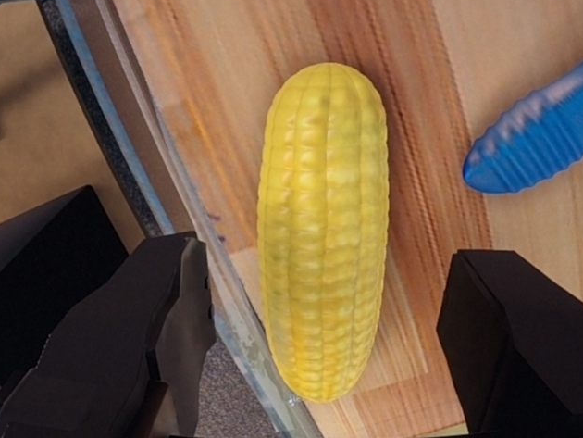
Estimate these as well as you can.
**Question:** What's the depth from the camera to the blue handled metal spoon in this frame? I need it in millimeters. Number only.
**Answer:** 115

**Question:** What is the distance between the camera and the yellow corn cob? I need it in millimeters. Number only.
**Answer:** 109

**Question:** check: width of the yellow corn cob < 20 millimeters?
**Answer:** no

